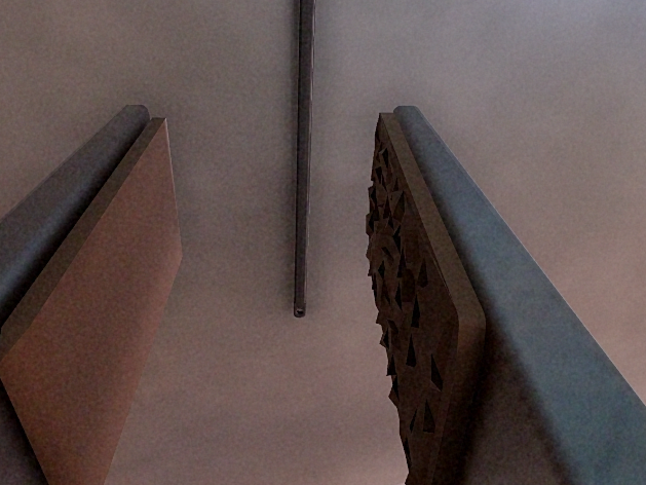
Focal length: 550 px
the thin dark rod at (x=301, y=194) depth	4.5 inches
viewer distance to the point at (x=20, y=145)	4.3 inches
camera range to the point at (x=595, y=234)	4.9 inches
camera-nearest of the point at (x=135, y=328) and the point at (x=313, y=226)	the point at (x=135, y=328)
estimated 3D distance, the thin dark rod at (x=301, y=194) to the point at (x=20, y=145)	2.3 inches
the point at (x=187, y=484) depth estimate	6.6 inches
